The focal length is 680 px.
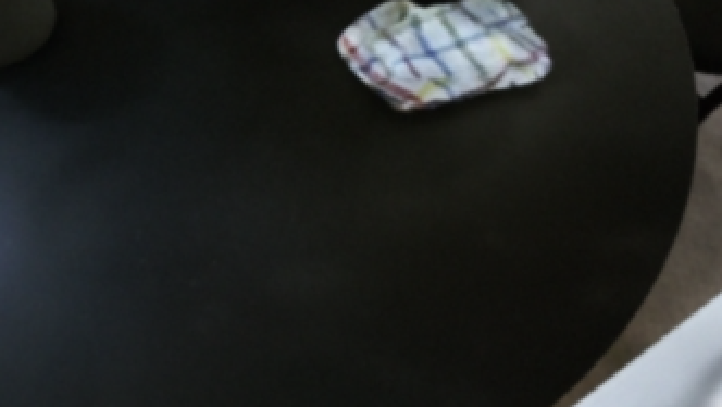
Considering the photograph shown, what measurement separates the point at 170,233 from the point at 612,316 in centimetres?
37.8

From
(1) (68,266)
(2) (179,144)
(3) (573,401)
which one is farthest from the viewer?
(3) (573,401)

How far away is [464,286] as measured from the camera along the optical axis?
1.928ft

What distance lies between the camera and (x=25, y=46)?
2.109ft

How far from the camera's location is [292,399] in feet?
1.71

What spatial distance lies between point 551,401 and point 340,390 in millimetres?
164

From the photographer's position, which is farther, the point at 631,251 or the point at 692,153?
the point at 692,153

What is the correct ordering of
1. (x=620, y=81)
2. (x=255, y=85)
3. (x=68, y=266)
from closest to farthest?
1. (x=68, y=266)
2. (x=255, y=85)
3. (x=620, y=81)

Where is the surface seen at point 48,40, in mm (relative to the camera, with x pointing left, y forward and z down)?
(317, 670, -166)

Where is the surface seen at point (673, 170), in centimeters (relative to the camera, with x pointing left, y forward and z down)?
(-29.3, 67.6, -3.1)

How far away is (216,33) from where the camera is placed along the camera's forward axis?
0.70 m

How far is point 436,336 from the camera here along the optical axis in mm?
562

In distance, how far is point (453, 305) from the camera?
1.894ft

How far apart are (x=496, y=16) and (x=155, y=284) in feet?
1.43

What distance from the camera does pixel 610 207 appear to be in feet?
2.12

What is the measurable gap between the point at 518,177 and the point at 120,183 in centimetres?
36.4

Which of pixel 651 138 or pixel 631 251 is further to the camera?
pixel 651 138

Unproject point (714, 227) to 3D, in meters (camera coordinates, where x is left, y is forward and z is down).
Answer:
(-0.768, 1.573, 0.052)

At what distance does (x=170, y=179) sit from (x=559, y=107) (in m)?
0.39

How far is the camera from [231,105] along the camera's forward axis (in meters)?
0.66

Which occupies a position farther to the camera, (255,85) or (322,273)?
(255,85)

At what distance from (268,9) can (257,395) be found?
409 millimetres

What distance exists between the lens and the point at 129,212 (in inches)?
22.98
